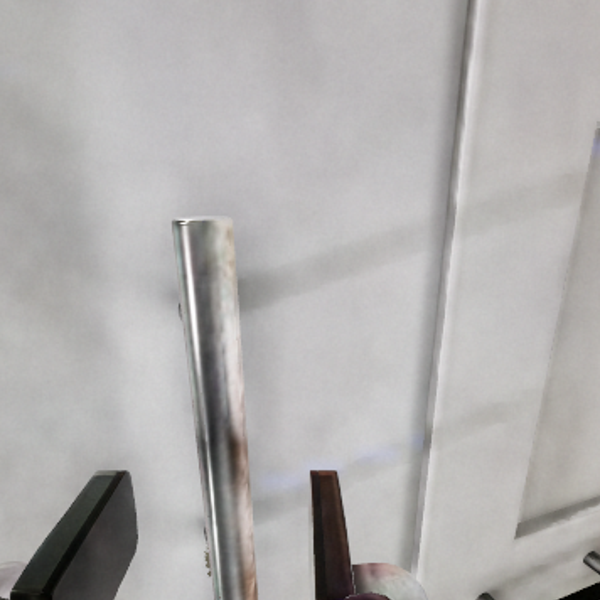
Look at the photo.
Query: Does the spot at (294, 194) lie beyond 5 cm of the camera? Reply YES or NO.
Result: YES
Query: Does the spot at (186, 22) lie beyond 30 cm of the camera? Reply YES or NO.
Result: NO
Query: Does the spot at (80, 498) lie beyond 5 cm of the camera? Reply YES or NO.
Result: YES
Query: Does the spot at (447, 565) lie beyond 10 cm of the camera? Reply YES or NO.
Result: YES
Query: Does the spot at (383, 245) lie beyond 20 cm of the camera? Reply YES or NO.
Result: NO
Query: Does the spot at (26, 391) lie beyond 20 cm of the camera? Reply YES or NO.
Result: NO
Query: Determine whether the spot at (562, 150) is located at a distance greater than 28 cm from the camera. Reply YES or NO.
Result: NO
